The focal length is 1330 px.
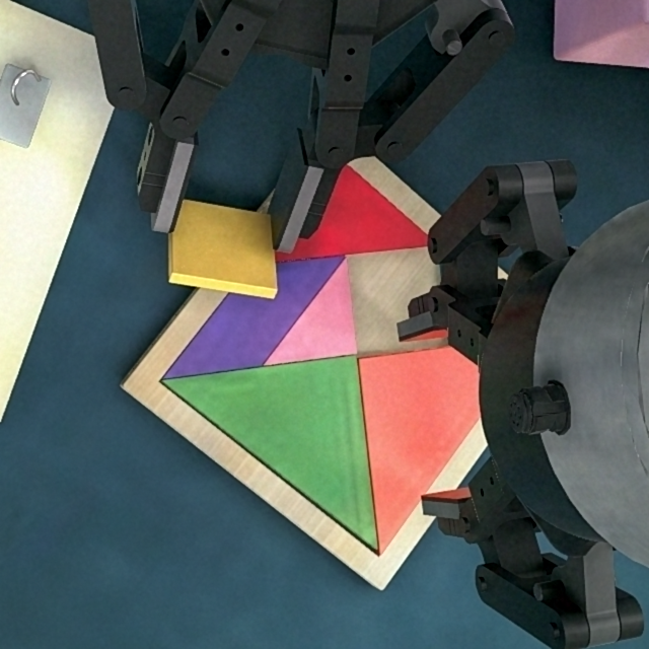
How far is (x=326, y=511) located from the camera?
478mm

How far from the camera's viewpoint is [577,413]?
0.269m

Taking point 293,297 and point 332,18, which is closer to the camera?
point 332,18

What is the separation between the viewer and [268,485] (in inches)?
18.38

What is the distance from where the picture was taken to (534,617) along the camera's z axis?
37.6 centimetres

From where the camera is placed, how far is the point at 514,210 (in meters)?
0.377

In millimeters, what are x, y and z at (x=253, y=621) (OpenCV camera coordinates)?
(-25, 105, 474)

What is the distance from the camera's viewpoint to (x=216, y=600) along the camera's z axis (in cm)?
47.0

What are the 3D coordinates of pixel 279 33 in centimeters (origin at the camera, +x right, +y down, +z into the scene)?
(-1.3, -8.6, 39.4)

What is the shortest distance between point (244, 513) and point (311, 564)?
0.103 ft

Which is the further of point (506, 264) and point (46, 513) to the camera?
point (506, 264)

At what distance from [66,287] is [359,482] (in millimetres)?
124

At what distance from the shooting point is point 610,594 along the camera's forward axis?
364 millimetres

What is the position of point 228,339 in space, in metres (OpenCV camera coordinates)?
(-0.033, 0.005, 0.462)

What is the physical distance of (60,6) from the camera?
45.3 cm

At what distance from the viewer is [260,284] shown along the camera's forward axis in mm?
435

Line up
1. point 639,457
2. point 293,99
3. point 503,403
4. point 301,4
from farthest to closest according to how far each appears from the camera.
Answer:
point 293,99 → point 301,4 → point 503,403 → point 639,457

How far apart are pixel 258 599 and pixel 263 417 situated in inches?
2.60

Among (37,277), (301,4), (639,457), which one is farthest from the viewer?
(37,277)

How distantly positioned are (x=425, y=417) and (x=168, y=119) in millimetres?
149

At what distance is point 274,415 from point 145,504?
5.4cm

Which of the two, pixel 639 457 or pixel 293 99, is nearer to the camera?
pixel 639 457

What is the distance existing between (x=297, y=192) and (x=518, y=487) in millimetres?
144
